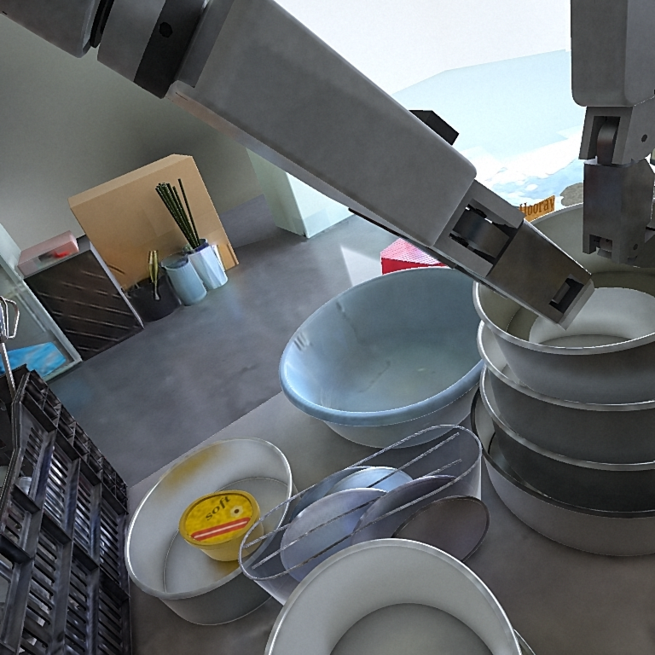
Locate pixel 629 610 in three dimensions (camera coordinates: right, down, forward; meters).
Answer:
(0.245, 0.229, 0.364)

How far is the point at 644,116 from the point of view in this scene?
0.294 meters

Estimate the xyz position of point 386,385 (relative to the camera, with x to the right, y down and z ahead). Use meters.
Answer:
(0.088, 0.086, 0.671)

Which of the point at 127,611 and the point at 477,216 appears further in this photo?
the point at 127,611

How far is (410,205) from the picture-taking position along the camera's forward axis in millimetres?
191

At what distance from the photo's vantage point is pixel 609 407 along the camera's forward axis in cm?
32.4

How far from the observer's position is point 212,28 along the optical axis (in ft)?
0.479

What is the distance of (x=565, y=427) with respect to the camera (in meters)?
0.360

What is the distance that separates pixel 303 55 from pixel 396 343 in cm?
61.7

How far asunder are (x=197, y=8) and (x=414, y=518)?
0.369 metres

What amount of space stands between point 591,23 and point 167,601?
0.577m

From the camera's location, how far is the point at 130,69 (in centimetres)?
19.1

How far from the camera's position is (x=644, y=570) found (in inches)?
15.11

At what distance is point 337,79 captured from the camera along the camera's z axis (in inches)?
6.30

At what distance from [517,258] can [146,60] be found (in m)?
0.196

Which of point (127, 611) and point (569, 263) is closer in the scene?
point (569, 263)

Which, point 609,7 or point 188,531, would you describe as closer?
point 609,7

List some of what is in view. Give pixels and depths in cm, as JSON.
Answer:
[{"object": "yellow oval tub", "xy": [218, 536], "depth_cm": 48.9}, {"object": "silver round cake pan", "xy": [144, 563], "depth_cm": 49.6}, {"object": "black plastic crate", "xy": [103, 508], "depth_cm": 58.0}]
